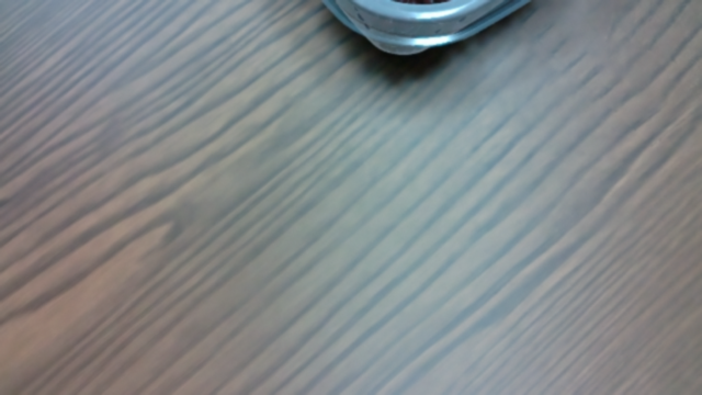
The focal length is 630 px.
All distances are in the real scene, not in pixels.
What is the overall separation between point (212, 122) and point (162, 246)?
5.9 centimetres

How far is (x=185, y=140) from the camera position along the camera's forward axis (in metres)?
0.28

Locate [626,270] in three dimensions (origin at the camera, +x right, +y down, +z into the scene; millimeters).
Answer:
(119, 31, 271)

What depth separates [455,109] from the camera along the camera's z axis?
0.929 ft

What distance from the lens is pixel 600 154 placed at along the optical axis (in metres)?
0.28

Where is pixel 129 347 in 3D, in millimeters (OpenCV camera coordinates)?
(-94, 64, 268)

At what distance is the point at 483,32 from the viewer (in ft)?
0.95

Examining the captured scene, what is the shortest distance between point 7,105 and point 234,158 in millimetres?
107

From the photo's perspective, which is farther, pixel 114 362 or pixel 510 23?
pixel 510 23

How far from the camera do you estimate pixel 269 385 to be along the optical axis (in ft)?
0.87

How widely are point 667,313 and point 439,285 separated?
0.10 meters

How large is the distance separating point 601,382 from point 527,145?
10.6 cm

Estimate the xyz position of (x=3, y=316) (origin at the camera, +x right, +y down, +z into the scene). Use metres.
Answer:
(-0.150, 0.051, 0.271)

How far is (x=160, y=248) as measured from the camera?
0.28 metres

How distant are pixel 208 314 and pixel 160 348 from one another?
2.5cm

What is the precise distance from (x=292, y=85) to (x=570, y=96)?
4.97 inches

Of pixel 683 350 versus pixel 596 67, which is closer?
pixel 683 350

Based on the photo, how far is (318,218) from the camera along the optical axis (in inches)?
10.86

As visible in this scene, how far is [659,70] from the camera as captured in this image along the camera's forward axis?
0.28 meters

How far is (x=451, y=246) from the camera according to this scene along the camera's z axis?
0.896 feet
